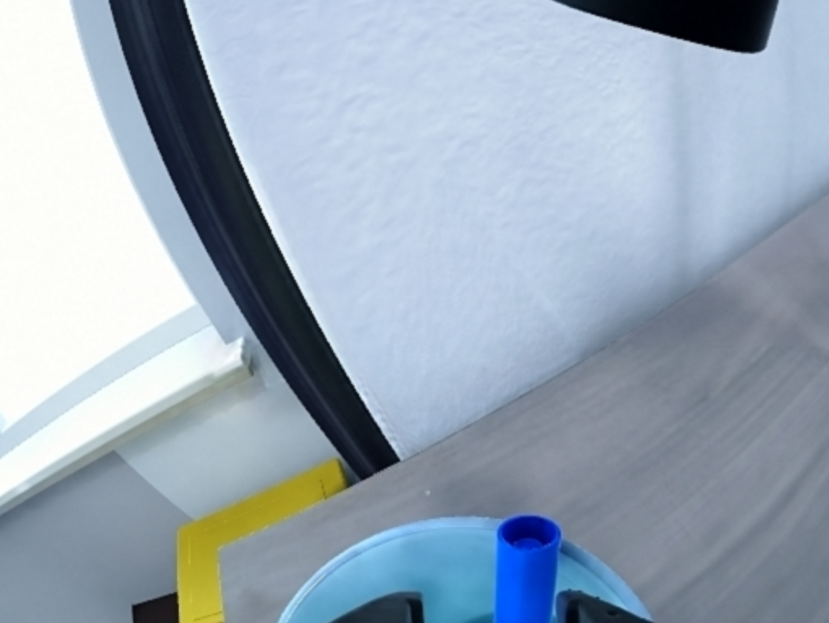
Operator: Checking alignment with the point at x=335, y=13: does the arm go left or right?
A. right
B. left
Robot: B.
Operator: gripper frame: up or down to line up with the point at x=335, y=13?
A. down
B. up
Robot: B.
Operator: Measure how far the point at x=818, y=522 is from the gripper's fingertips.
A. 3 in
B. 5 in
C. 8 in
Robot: C.
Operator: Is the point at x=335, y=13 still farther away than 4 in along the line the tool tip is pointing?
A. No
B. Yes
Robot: A.
